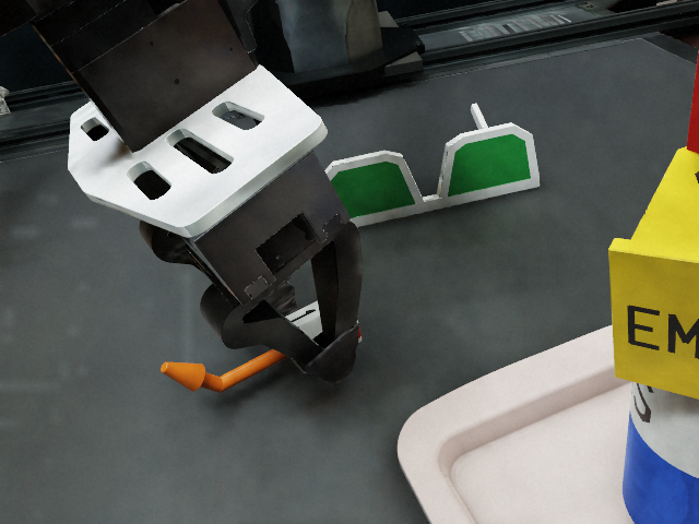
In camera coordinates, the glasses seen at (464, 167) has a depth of 351 mm.
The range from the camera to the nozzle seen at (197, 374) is 232 mm.
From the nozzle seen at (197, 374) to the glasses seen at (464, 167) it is 197 mm.
